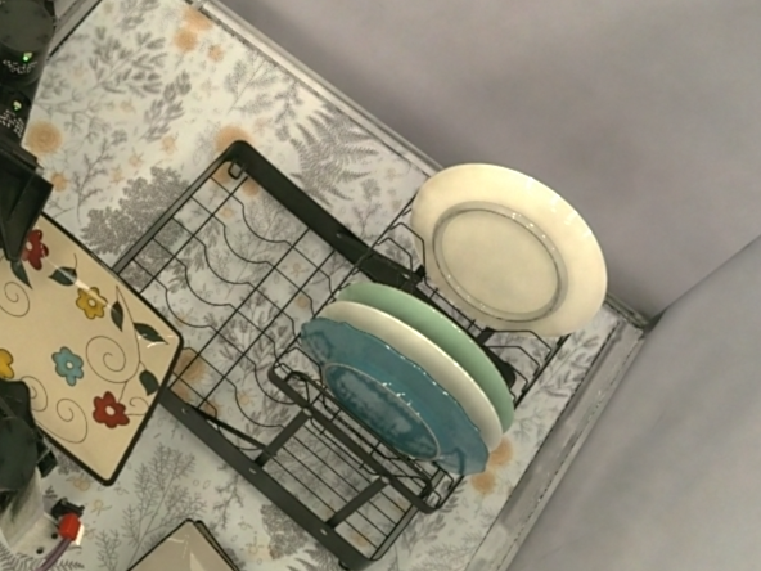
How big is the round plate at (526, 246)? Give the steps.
Actual size ≈ 20.3 cm
Edges: (412, 203), (604, 298)
Size in pixels = sqrt((604 - 412)^2 + (298 - 203)^2) = 214 px
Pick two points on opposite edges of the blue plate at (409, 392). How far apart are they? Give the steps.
Actual size ≈ 20.9 cm
Edges: (306, 322), (484, 471)
Size in pixels = sqrt((484 - 306)^2 + (471 - 322)^2) = 232 px
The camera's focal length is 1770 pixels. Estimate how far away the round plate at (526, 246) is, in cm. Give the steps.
Distance from the camera = focal length * actual size / size in pixels = 1770 * 20.3 / 214 = 167.9 cm
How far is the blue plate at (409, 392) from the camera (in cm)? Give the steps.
Distance from the camera = focal length * actual size / size in pixels = 1770 * 20.9 / 232 = 159.5 cm
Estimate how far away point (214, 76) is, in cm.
206.0
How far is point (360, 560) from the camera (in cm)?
180.8
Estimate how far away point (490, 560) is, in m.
1.924
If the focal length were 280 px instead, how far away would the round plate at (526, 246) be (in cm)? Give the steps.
Distance from the camera = focal length * actual size / size in pixels = 280 * 20.3 / 214 = 26.6 cm
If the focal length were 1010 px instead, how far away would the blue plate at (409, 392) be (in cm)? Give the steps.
Distance from the camera = focal length * actual size / size in pixels = 1010 * 20.9 / 232 = 91.0 cm
